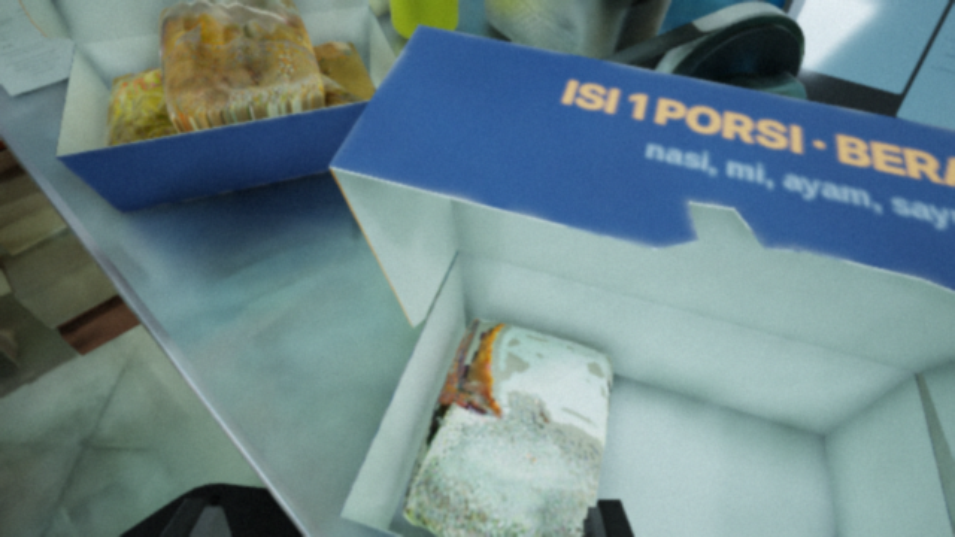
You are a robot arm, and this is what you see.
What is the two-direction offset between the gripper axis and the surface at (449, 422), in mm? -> Aligning the claw with the surface at (449, 422) in the end effector's frame takes 5 millimetres right and 36 millimetres down.
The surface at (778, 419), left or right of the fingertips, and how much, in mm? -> The side offset from the fingertips to the surface at (778, 419) works out to 141 millimetres right.
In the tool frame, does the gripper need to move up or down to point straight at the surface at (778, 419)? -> To aim directly at the surface at (778, 419), the end effector must shift, in its own frame, down.
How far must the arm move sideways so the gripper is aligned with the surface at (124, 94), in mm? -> For the fingers to line up with the surface at (124, 94), the hand should shift 184 millimetres left.
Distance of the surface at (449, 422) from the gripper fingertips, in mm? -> Measured from the fingertips, the surface at (449, 422) is 70 millimetres away.
